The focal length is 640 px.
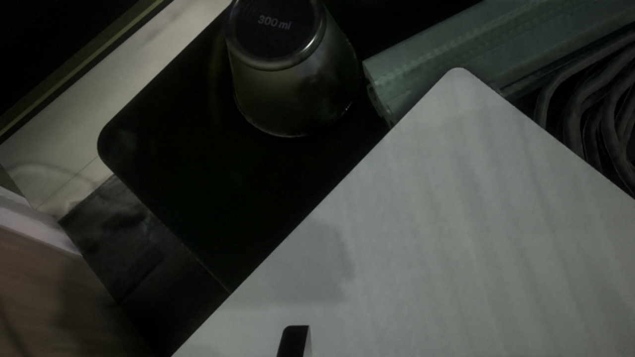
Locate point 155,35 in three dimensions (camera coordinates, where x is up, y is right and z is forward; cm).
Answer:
(28.3, -32.2, 127.0)

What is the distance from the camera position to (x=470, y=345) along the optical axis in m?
0.25

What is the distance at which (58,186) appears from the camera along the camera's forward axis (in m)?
1.20

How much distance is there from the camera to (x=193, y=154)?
1.142 ft

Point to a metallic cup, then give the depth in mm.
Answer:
(293, 43), 292 mm

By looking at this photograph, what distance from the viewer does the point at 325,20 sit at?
0.29 m

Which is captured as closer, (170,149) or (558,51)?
(558,51)

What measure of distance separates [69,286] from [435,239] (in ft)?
2.76

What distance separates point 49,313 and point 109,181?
1.301 ft

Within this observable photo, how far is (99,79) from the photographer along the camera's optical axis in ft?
4.13

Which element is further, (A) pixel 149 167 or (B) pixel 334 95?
(A) pixel 149 167

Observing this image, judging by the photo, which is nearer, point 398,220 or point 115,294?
point 398,220

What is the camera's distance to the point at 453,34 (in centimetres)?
29.4

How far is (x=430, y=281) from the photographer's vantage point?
25.8 cm

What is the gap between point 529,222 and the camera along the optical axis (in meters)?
0.26

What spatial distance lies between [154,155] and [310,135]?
0.09 meters

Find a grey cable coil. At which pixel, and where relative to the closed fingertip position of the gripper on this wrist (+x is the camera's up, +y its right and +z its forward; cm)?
(606, 94), offset (8.0, 9.1, 13.0)

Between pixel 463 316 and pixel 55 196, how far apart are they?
108.9cm

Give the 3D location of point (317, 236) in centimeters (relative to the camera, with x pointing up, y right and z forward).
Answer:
(-2.5, 0.0, 27.1)
